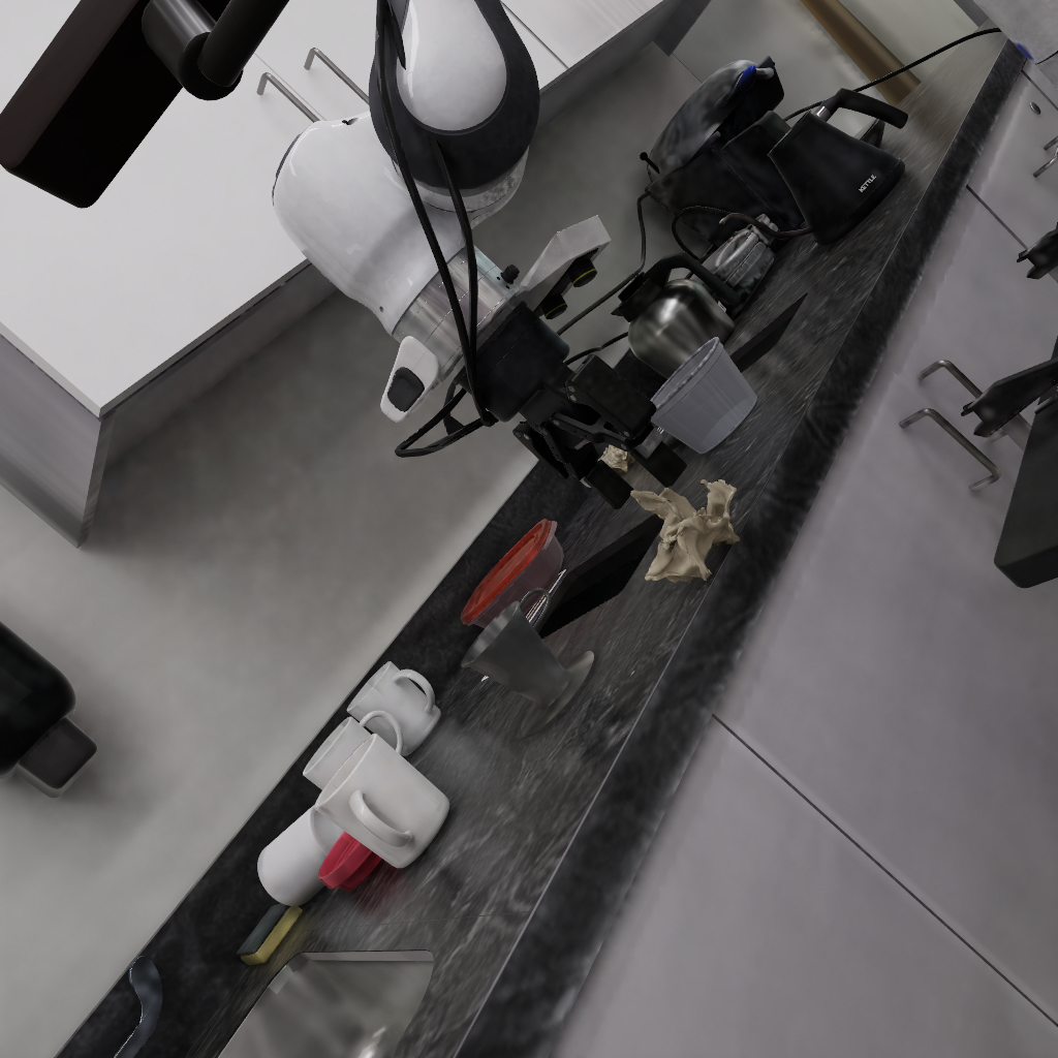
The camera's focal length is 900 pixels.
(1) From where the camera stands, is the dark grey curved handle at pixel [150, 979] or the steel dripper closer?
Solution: the steel dripper
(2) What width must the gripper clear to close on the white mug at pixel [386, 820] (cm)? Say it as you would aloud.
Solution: seven centimetres
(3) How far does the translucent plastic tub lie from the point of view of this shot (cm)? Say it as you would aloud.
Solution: ninety-five centimetres
